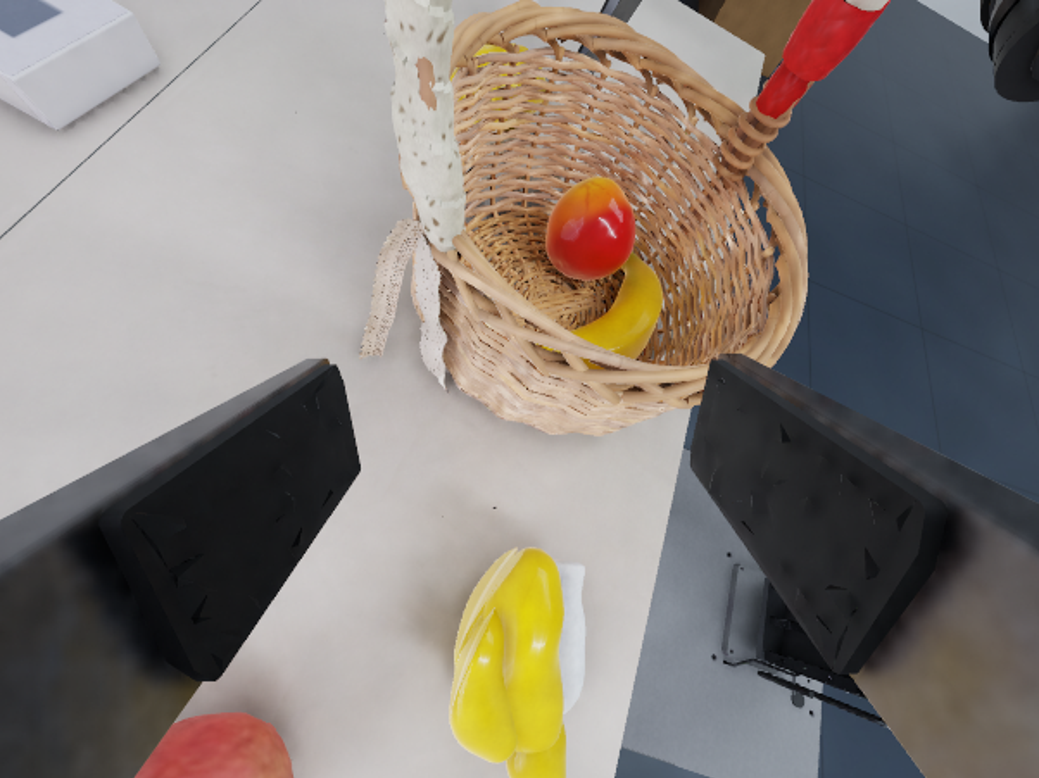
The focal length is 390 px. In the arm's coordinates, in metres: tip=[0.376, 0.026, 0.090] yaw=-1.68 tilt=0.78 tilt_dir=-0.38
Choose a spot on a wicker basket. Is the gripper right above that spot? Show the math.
Wicker basket: at (530, 395)
Where the gripper would land: (457, 494)
Error right in the picture ≈ 0.025 m
Error up in the picture ≈ 0.037 m
Picture right, in the arm's axes = (cos(yaw), sin(yaw)) = (cos(-1.68), sin(-1.68)) = (-0.109, -0.994)
Picture up, in the arm's axes = (-sin(yaw), cos(yaw)) = (0.994, -0.109)
Move = error right × picture right + error up × picture up = 0.025 × (-0.109, -0.994) + 0.037 × (0.994, -0.109) = (0.034, -0.029) m
Target = tip + move = (0.376, 0.026) + (0.034, -0.029) = (0.410, -0.003) m
Distance to move = √(0.034² + (-0.029)²) = 0.045 m
Lined up (within 0.02 m)? 0.045 ≥ 0.02, so no
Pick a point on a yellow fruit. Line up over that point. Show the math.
Yellow fruit: at (518, 675)
Where the gripper would land: (457, 494)
Error right in the picture ≈ 0.019 m
Error up in the picture ≈ -0.071 m
Picture right, in the arm's axes = (cos(yaw), sin(yaw)) = (cos(-1.68), sin(-1.68)) = (-0.109, -0.994)
Picture up, in the arm's axes = (-sin(yaw), cos(yaw)) = (0.994, -0.109)
Move = error right × picture right + error up × picture up = 0.019 × (-0.109, -0.994) + (-0.071) × (0.994, -0.109) = (-0.073, -0.011) m
Target = tip + move = (0.376, 0.026) + (-0.073, -0.011) = (0.303, 0.015) m
Distance to move = √((-0.073)² + (-0.011)²) = 0.074 m
Lined up already (within 0.02 m)? 0.074 ≥ 0.02, so no
